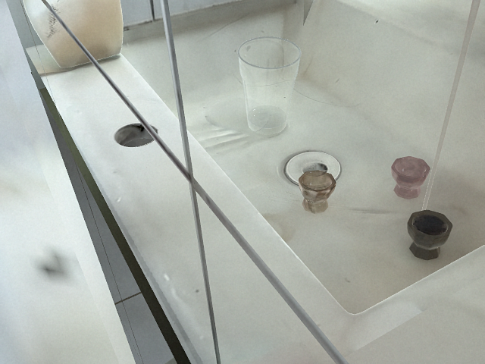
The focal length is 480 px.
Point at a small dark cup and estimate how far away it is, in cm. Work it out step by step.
Pixel: (435, 226)
Edge pixels: (414, 256), (436, 212)
Size in the image = sqrt((436 - 414)^2 + (256 - 212)^2) = 49 px
Actual size: about 4.2 cm
Depth = focal length * actual size / size in the image = 480 * 4.2 / 49 = 41.1 cm
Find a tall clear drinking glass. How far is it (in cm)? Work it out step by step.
Pixel: (269, 100)
Edge pixels: (269, 36), (269, 134)
Size in the image = 134 - 36 = 98 px
Actual size: about 11.3 cm
Depth = focal length * actual size / size in the image = 480 * 11.3 / 98 = 55.3 cm
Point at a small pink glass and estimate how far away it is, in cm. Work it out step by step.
Pixel: (403, 171)
Edge pixels: (397, 194), (416, 157)
Size in the image = sqrt((416 - 397)^2 + (194 - 157)^2) = 42 px
Actual size: about 4.0 cm
Depth = focal length * actual size / size in the image = 480 * 4.0 / 42 = 45.7 cm
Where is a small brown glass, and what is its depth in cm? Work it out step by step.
Pixel: (318, 184)
Edge pixels: (315, 170), (321, 211)
Size in the image = sqrt((321 - 315)^2 + (211 - 170)^2) = 41 px
Actual size: about 4.1 cm
Depth = focal length * actual size / size in the image = 480 * 4.1 / 41 = 48.0 cm
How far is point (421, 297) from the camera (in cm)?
26.1
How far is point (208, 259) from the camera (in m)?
0.284
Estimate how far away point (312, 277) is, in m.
0.274
